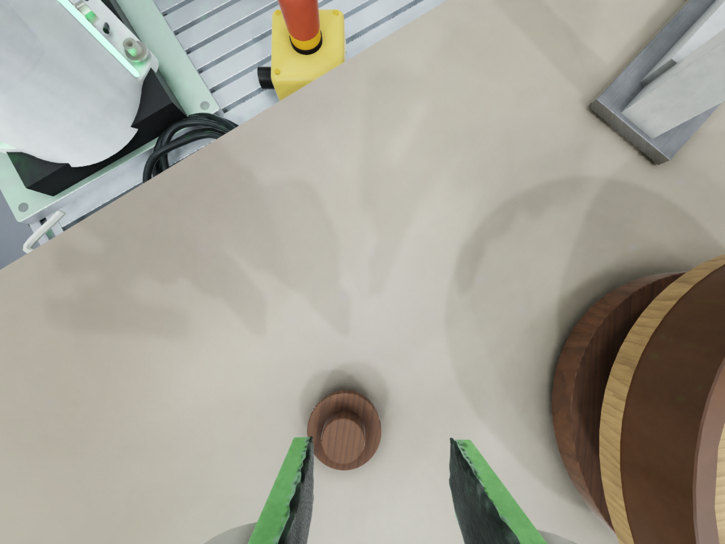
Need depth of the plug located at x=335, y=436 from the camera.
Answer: Roughly 117 millimetres.
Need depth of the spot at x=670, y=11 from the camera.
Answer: Roughly 156 millimetres.
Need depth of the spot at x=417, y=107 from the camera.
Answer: Roughly 152 millimetres.
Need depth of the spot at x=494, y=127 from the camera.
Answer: Roughly 150 millimetres.
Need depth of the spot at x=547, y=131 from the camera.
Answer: Roughly 150 millimetres.
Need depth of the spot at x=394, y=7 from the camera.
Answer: Roughly 298 millimetres.
